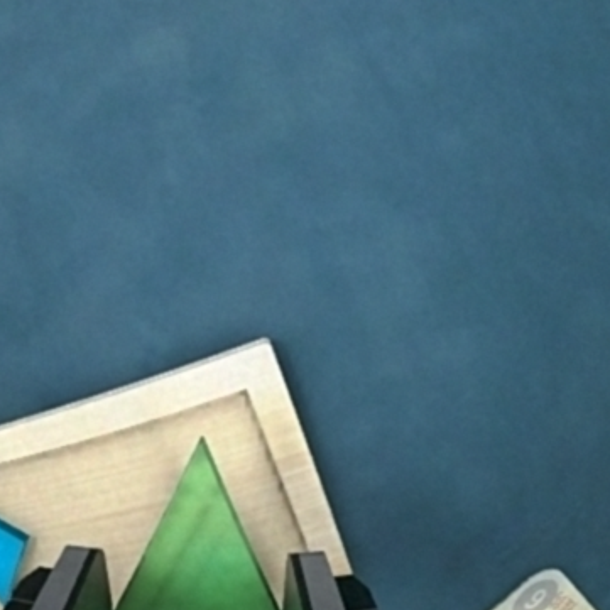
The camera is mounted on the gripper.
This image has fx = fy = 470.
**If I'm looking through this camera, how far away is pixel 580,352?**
Roughly 13.0 cm

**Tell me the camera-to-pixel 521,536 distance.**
Roughly 13.6 cm

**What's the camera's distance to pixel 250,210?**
Roughly 11.2 cm

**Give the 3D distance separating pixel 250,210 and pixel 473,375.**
Roughly 7.6 cm

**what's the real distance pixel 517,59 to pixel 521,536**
Roughly 15.0 cm

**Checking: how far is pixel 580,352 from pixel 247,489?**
Roughly 10.7 cm

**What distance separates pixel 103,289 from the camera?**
Roughly 10.9 cm

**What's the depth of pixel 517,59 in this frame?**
Roughly 11.8 cm

